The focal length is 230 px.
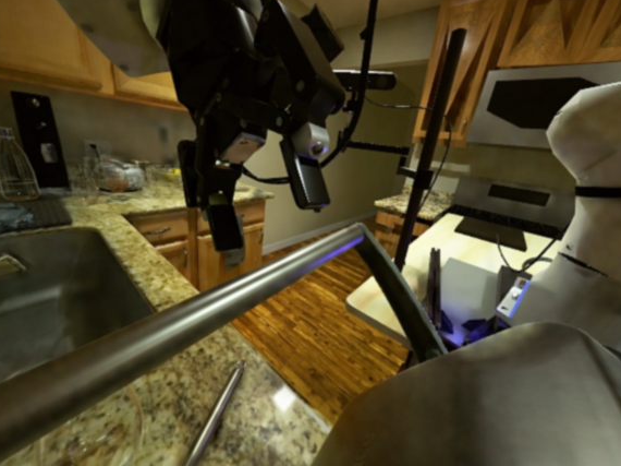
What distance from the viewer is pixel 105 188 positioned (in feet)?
3.757

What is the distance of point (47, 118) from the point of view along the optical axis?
97.3 centimetres

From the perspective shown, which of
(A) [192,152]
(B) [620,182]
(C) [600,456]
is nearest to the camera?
(C) [600,456]

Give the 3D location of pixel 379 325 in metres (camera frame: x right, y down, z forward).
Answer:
(0.134, 0.179, 0.470)

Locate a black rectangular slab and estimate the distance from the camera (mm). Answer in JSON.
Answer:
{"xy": [38, 109], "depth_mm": 945}

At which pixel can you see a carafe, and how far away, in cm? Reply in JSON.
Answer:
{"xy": [12, 170], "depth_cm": 86.3}

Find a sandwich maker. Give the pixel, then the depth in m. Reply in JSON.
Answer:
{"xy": [483, 414], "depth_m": 0.107}

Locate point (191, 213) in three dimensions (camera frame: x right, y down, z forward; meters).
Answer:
(-0.661, -0.115, 1.250)

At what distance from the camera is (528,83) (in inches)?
52.46

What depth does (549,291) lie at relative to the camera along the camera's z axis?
381 mm

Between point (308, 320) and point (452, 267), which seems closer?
point (452, 267)

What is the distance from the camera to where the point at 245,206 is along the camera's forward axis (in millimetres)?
1497

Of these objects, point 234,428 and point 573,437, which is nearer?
point 573,437

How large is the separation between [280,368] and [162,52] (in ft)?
5.028

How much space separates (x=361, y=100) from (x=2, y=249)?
1094mm

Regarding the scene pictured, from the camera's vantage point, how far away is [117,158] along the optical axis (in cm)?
134.5

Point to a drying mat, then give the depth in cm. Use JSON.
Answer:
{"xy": [46, 217], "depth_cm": 79.7}

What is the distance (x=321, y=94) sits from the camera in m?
0.105

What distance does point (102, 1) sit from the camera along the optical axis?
0.137 m

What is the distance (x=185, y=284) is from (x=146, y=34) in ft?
1.737

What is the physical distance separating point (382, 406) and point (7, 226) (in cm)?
111.7
